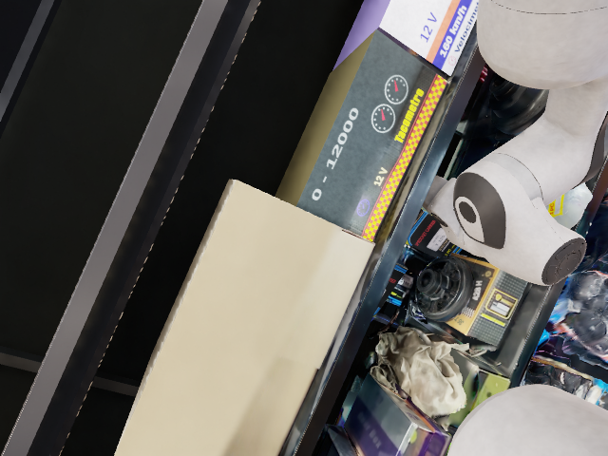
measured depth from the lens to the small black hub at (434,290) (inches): 24.3
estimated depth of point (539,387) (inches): 7.1
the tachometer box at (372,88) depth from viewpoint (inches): 18.2
